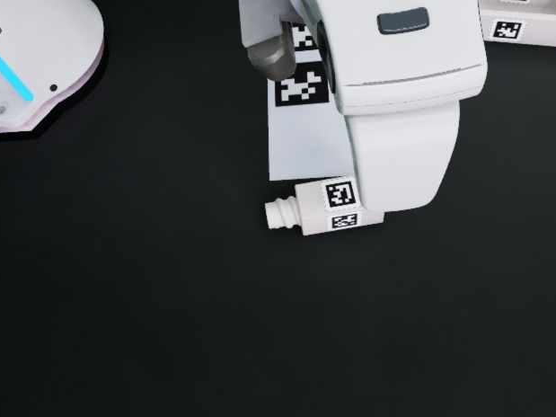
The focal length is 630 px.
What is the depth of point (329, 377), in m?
0.445
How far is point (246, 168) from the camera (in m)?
0.534
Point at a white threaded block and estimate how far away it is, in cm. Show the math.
Pixel: (330, 200)
Edge pixels: (319, 180), (328, 231)
Apparent span = √((328 − 319)² + (231 − 180)²) = 52 px
Physical span ≈ 4.1 cm
Distance from the camera = focal length × physical span ÷ apparent span = 630 × 4.1 ÷ 52 = 49.7 cm
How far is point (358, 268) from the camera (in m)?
0.478
